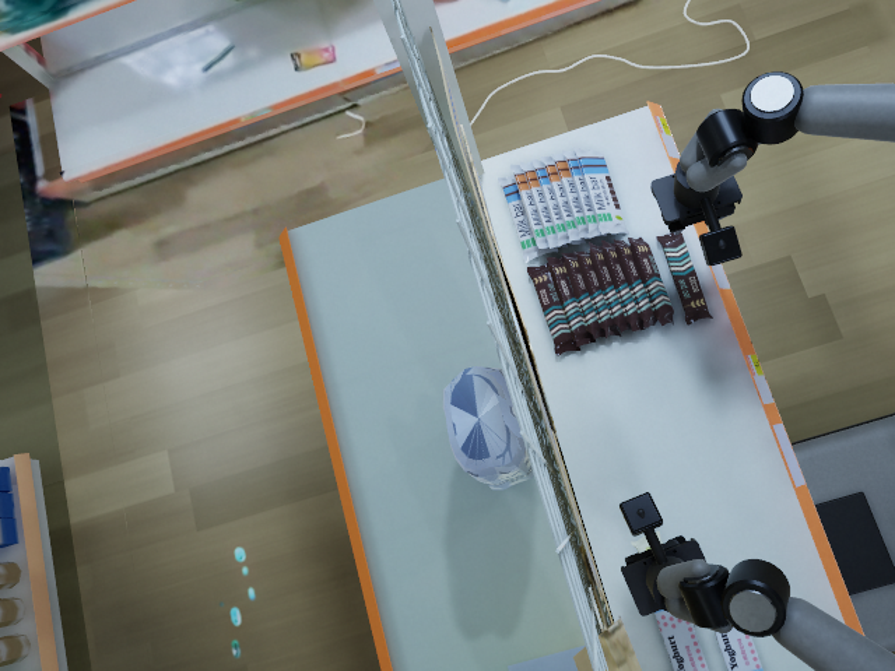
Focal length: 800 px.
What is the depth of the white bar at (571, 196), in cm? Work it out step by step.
Actual size ≈ 14.6 cm
Endpoints: (557, 153), (585, 237)
Size in the image = √((585 - 557)² + (237 - 153)²) = 89 px
Depth = focal length · actual size / size in the image = 800 · 14.6 / 89 = 131.2 cm
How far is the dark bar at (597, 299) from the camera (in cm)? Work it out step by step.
Actual size ≈ 14.0 cm
Endpoints: (579, 251), (612, 335)
Size in the image = √((612 - 579)² + (335 - 251)²) = 90 px
Depth = focal length · actual size / size in the image = 800 · 14.0 / 90 = 124.4 cm
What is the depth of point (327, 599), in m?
2.111
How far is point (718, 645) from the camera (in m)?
1.095
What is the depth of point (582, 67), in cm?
232.0
